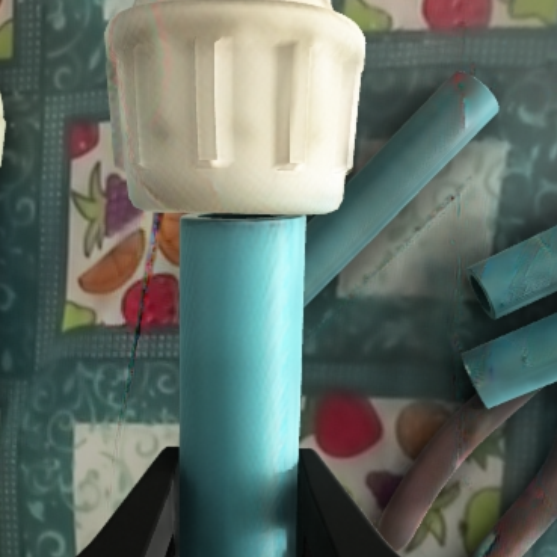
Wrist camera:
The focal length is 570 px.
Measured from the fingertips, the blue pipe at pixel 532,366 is 12.9 centimeters away.
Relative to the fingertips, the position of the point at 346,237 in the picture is higher.
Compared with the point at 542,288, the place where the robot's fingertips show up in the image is lower.
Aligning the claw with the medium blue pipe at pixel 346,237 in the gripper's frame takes 3.8 centimeters right and 0.4 centimeters up.
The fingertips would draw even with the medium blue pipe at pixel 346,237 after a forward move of 10.8 centimeters.
